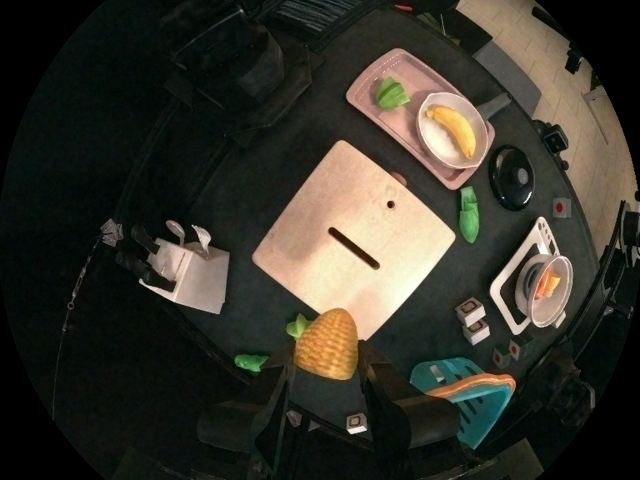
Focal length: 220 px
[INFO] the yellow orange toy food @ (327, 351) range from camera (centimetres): 10.3
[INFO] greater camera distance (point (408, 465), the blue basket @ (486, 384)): blue basket @ (486, 384)
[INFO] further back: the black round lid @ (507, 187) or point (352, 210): black round lid @ (507, 187)
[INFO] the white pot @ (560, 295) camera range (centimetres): 20.9
